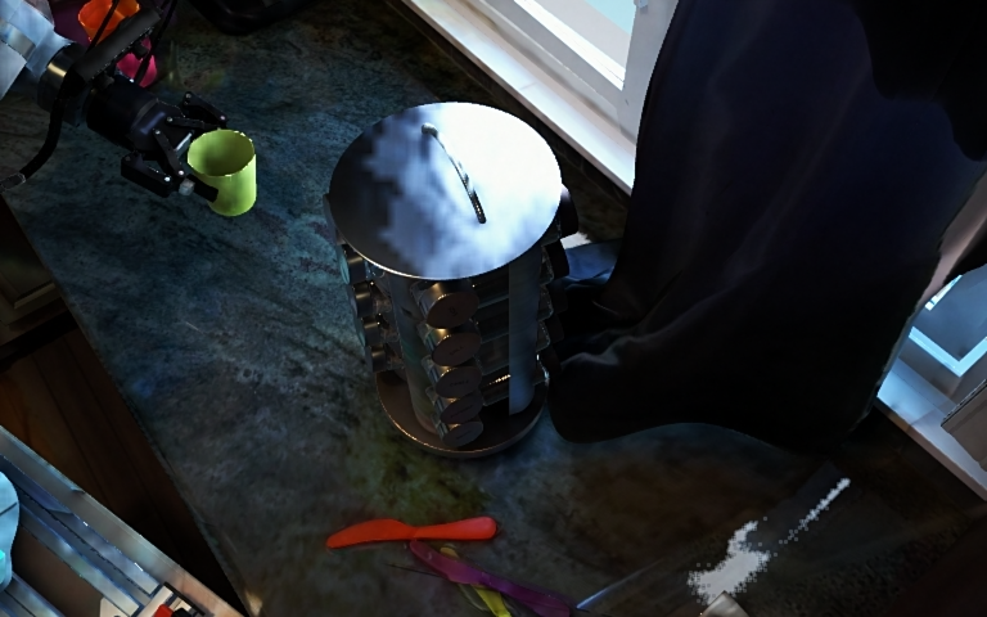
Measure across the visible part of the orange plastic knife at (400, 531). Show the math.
Real size: about 16.9 cm
Opposite edges: (331, 535), (497, 526)
Size in pixels = sqrt((497 - 331)^2 + (535 - 526)^2) = 166 px
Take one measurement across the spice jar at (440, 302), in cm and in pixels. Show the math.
Real size: about 4.4 cm
Opposite edges: (421, 312), (472, 287)
Size in pixels = sqrt((472 - 421)^2 + (312 - 287)^2) = 57 px
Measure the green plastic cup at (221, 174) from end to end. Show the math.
Real size: about 10.1 cm
Opposite edges: (221, 130), (221, 214)
Size in pixels = 214 - 130 = 84 px
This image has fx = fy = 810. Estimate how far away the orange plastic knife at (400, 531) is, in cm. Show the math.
Distance = focal length * real size / size in pixels = 810 * 16.9 / 166 = 82.5 cm
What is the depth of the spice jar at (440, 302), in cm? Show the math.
Distance = focal length * real size / size in pixels = 810 * 4.4 / 57 = 62.5 cm
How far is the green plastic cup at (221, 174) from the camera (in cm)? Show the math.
Distance = focal length * real size / size in pixels = 810 * 10.1 / 84 = 97.4 cm
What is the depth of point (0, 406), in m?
1.898
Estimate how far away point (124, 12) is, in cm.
113.2
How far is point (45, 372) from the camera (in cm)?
194.9
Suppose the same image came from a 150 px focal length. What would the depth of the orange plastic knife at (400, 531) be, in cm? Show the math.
Distance = focal length * real size / size in pixels = 150 * 16.9 / 166 = 15.3 cm
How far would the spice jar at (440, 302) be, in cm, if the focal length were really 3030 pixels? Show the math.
Distance = focal length * real size / size in pixels = 3030 * 4.4 / 57 = 233.9 cm
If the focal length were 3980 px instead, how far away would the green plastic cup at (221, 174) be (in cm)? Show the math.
Distance = focal length * real size / size in pixels = 3980 * 10.1 / 84 = 478.5 cm
